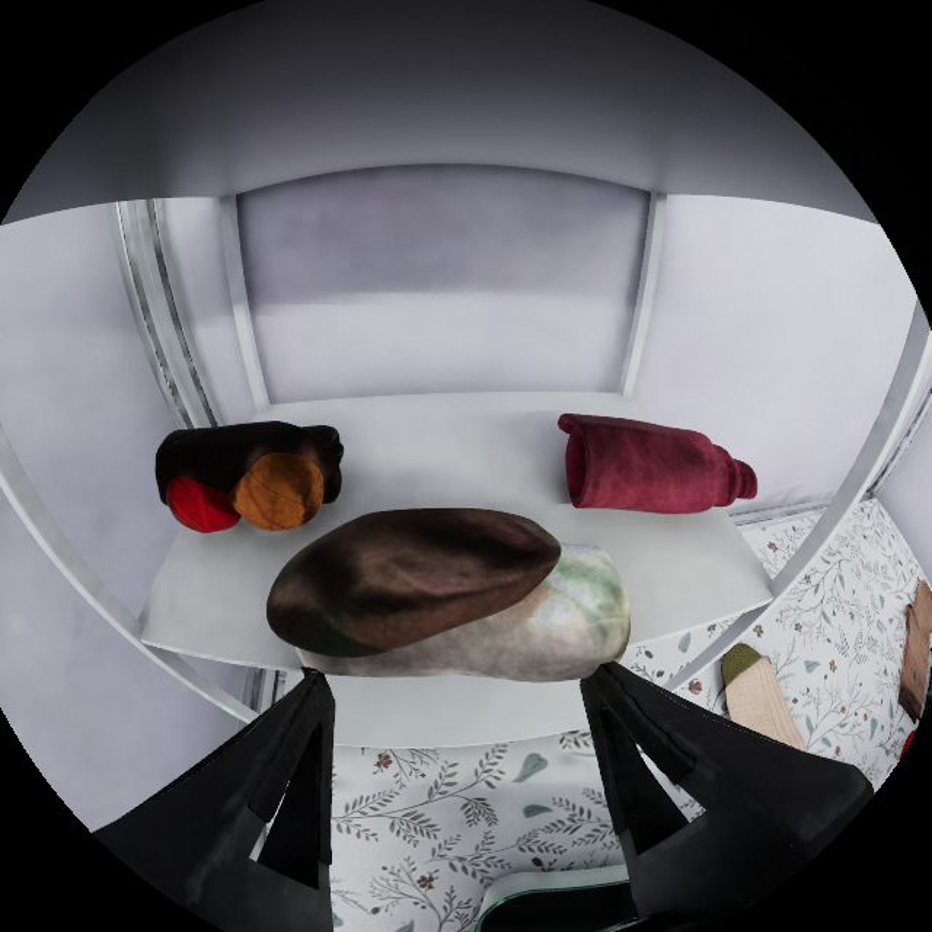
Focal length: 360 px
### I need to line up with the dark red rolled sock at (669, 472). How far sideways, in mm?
Right: 93 mm.

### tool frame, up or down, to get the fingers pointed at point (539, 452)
Up.

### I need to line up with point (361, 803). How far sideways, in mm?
Left: 75 mm.

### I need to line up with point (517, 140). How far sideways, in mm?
Right: 32 mm.

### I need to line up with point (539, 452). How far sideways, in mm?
Right: 56 mm.

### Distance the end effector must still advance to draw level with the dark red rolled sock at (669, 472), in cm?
5.7 cm.

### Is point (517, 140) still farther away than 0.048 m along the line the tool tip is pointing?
Yes.

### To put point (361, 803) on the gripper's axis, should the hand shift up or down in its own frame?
Down.

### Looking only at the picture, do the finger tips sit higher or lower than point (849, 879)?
Higher.

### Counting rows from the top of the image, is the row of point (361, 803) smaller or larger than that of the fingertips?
Larger.

